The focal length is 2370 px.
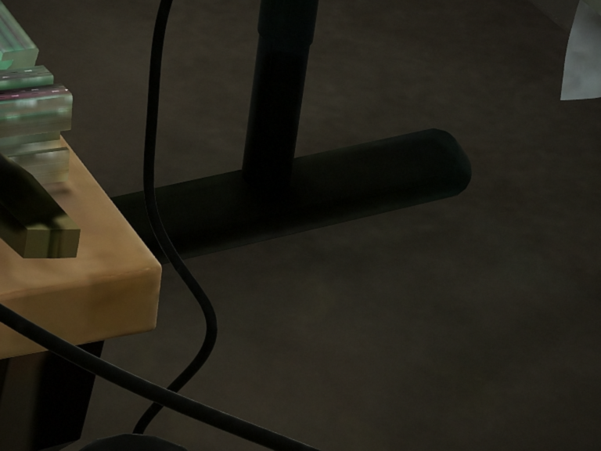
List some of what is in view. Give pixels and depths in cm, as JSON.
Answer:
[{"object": "black power cord", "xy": [153, 94], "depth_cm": 124.7}]

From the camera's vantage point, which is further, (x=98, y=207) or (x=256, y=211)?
(x=256, y=211)

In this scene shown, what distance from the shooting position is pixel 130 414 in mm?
1918

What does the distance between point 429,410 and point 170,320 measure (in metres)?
0.24

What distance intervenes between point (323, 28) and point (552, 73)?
246 millimetres

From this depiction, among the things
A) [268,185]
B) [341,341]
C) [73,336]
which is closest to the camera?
[73,336]

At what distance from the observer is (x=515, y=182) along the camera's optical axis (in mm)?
2294

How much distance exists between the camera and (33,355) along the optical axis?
878mm

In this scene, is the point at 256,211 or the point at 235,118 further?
the point at 235,118

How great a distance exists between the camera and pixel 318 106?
2371mm

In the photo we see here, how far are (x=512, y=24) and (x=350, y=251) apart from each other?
0.51 meters

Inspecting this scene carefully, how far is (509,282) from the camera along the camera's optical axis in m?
2.15

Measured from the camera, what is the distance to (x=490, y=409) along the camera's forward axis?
198.1 centimetres

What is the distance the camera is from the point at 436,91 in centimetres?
242.6

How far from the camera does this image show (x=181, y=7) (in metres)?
2.51

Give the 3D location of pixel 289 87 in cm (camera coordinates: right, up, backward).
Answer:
(-1.0, 12.3, -210.4)

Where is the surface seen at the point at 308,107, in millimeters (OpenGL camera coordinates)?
(8, 118, -2367)

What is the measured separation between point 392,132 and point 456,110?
8.8 centimetres
